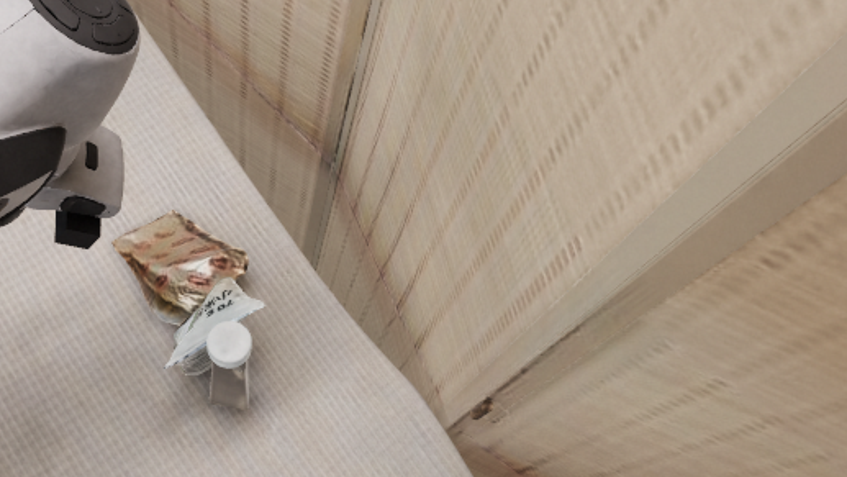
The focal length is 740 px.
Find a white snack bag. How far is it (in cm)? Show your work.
Location: (192, 335)
Edges: (178, 365), (242, 291)
Size in the image = √((242 - 178)² + (365 - 291)²) = 98 px
Real size ≈ 10.3 cm
Distance from the camera = focal length · real size / size in the image = 740 · 10.3 / 98 = 77.8 cm
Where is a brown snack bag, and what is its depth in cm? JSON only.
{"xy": [169, 254], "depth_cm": 81.9}
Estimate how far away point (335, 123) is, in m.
1.142
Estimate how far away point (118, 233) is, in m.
0.863
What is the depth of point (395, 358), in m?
1.065
